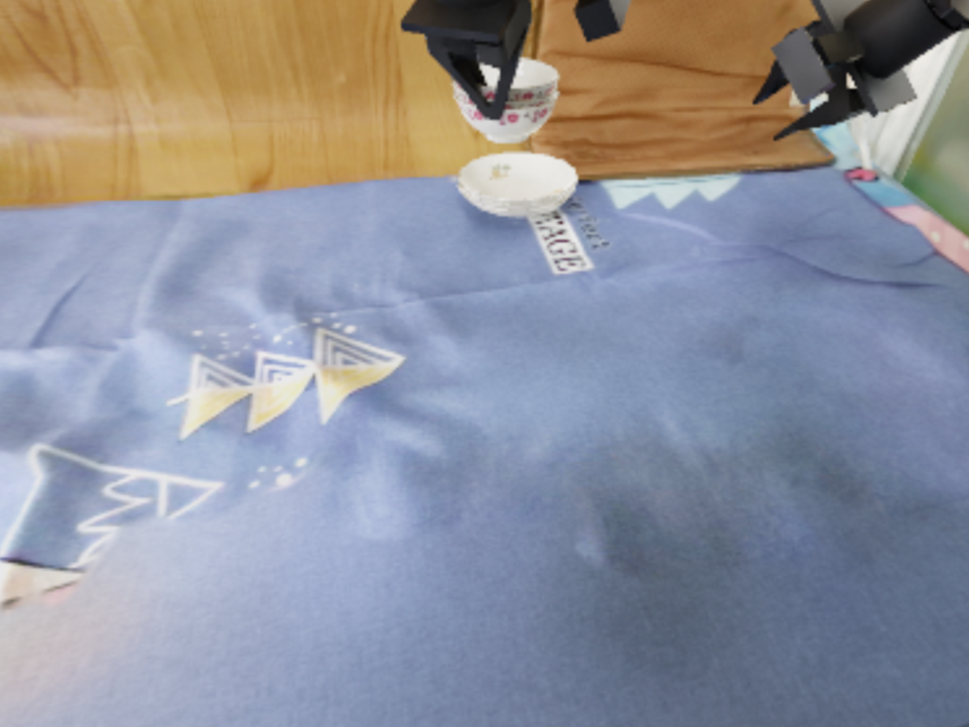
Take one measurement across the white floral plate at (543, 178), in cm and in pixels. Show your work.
Real size: about 11.2 cm
Opposite edges: (459, 179), (575, 179)
Size in the image = 575 - 459 = 116 px
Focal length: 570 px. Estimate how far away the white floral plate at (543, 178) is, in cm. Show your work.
Distance = focal length * real size / size in the image = 570 * 11.2 / 116 = 55.0 cm
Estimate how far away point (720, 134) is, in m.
0.70
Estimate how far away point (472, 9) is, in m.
0.37
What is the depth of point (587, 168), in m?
0.63
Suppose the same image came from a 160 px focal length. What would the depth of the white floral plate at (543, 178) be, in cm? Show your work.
Distance = focal length * real size / size in the image = 160 * 11.2 / 116 = 15.4 cm
